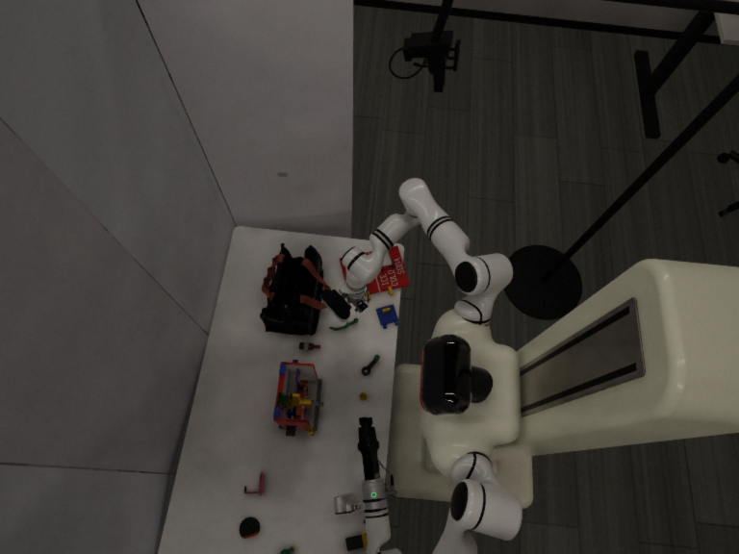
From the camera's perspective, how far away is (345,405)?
148.6 cm

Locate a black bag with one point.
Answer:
(286, 314)

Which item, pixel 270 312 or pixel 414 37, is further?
pixel 270 312

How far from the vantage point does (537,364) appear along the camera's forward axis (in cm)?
96.2

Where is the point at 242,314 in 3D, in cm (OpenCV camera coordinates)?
(-40.6, 11.9, 158.1)

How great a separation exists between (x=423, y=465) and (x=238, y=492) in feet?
2.38

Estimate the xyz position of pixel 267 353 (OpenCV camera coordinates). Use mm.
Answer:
(-319, 238, 1536)

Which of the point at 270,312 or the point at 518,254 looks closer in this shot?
the point at 270,312

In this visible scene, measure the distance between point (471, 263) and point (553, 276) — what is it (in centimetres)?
158.8

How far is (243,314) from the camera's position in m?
1.58

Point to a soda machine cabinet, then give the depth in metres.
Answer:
(312, 423), 1.449 metres

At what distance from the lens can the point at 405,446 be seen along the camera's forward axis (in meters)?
1.85

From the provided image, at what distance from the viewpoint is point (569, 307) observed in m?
2.41

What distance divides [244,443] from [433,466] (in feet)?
2.39

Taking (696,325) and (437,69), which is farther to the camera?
(437,69)

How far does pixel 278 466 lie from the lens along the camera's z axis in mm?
1413

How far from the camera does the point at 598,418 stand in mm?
711

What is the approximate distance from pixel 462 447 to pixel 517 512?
15.0 centimetres

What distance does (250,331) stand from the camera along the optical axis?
1.56 m
